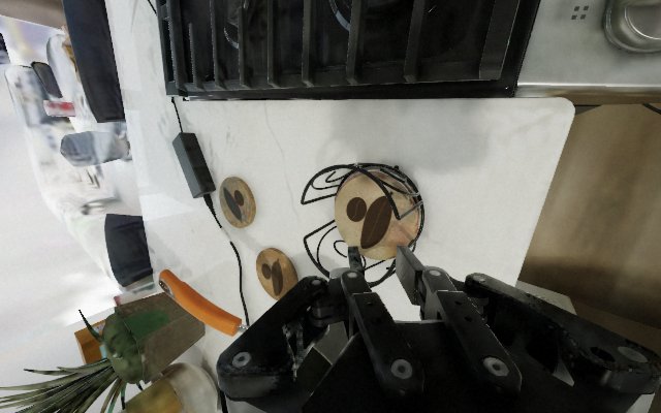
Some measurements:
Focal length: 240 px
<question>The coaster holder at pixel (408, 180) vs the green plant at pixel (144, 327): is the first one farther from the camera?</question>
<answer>no</answer>
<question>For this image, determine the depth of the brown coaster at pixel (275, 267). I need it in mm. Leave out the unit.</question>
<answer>416</answer>
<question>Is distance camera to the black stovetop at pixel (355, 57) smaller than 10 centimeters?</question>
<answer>no</answer>
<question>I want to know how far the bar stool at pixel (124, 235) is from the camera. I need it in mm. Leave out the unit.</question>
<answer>862</answer>
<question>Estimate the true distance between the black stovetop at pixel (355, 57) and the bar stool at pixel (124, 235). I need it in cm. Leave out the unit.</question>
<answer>102.1</answer>
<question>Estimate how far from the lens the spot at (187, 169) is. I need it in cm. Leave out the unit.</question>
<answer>47.6</answer>
